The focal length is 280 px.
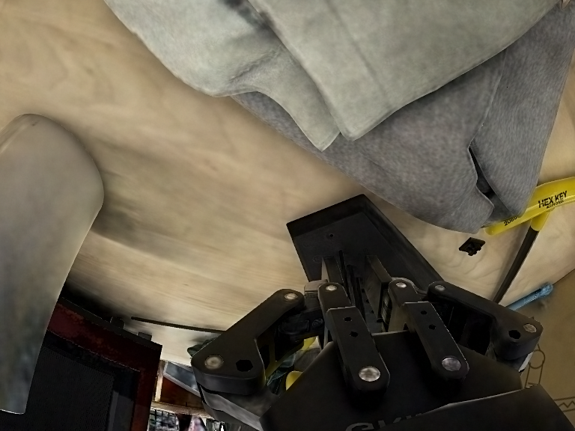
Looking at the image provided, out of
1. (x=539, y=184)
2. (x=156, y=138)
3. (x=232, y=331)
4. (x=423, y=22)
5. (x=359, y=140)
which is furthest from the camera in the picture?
(x=539, y=184)

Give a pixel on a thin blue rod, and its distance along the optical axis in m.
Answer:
[545,290], 0.296 m

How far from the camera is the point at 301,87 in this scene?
0.086 metres

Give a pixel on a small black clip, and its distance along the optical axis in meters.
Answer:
(472, 249), 0.216 meters

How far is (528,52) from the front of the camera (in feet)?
0.231

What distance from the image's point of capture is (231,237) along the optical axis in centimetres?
20.6

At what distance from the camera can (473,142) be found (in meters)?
0.100

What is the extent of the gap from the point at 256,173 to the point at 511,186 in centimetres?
14.8

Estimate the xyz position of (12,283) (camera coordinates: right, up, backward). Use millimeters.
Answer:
(-125, -31, -82)

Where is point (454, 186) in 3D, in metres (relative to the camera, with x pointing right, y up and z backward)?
(0.071, 0.012, -0.105)

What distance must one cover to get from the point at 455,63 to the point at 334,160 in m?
0.077

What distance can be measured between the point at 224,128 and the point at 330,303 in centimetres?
10.1

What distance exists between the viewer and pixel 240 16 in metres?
0.068

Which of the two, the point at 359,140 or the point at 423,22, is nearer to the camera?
the point at 423,22

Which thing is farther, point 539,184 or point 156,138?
point 539,184

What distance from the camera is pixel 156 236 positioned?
0.205 m

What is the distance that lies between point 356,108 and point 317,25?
0.093 feet

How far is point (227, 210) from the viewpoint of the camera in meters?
0.185

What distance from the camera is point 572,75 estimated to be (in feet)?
0.318
